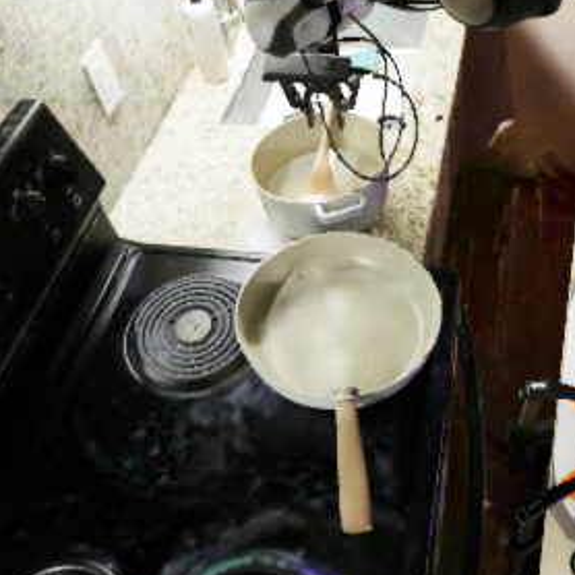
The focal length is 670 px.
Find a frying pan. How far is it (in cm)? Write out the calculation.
Pixel: (296, 331)
Opposite edges: (238, 341), (392, 395)
Span in the image = sqrt((392 - 238)**2 + (395 - 341)**2) = 163 px
Real span ~ 21.9 cm
Depth = focal length * real span / span in the image = 670 * 21.9 / 163 = 90.0 cm
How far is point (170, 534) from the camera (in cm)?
83.5
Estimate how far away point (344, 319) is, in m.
0.98
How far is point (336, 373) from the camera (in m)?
0.93
